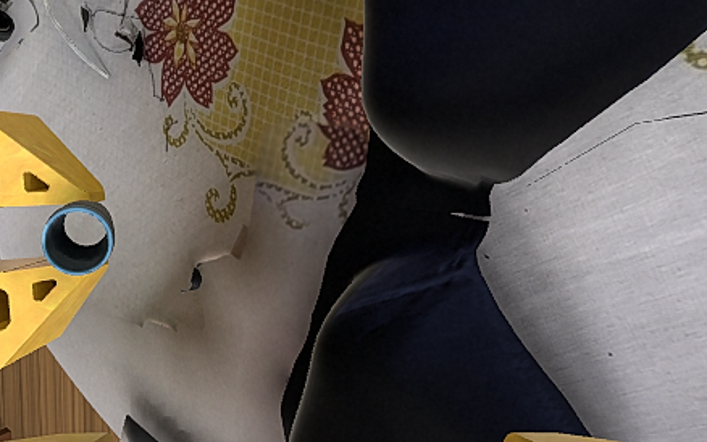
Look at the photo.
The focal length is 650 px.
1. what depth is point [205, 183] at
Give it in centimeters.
30.2 centimeters.
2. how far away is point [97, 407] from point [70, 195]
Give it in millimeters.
268 millimeters.
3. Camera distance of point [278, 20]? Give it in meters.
0.265 meters.
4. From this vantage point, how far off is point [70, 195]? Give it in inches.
6.3 inches.
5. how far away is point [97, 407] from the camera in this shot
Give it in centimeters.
38.3 centimeters.
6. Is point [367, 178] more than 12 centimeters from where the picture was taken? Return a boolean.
True
